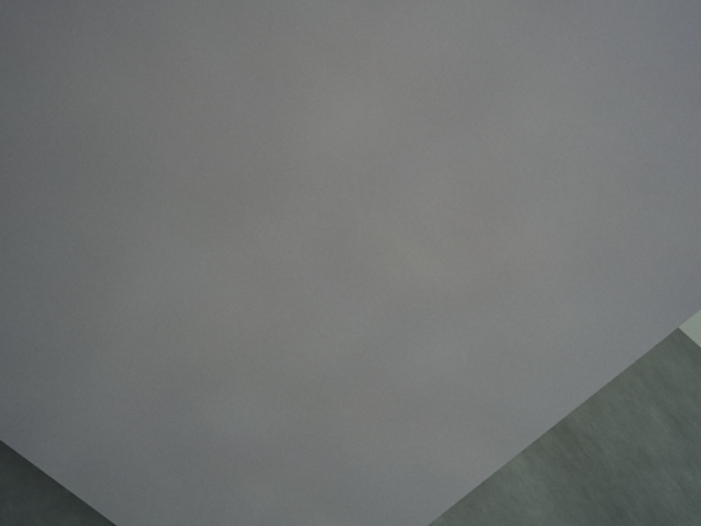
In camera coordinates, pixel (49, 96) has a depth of 159 centimeters.
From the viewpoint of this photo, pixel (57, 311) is 176 centimeters away.
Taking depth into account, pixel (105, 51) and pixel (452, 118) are 52 centimeters apart.
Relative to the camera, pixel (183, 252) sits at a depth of 167 centimeters.
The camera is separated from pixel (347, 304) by 168 centimeters.
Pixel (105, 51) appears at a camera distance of 154 centimeters.
